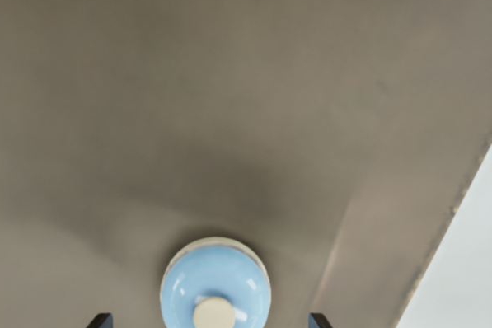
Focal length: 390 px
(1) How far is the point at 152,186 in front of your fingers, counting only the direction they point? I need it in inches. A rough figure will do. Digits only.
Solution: 2
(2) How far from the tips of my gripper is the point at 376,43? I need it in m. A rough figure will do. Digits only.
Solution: 0.18
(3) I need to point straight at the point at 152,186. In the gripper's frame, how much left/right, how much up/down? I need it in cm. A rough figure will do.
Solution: left 4 / up 6
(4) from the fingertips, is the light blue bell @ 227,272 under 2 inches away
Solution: yes
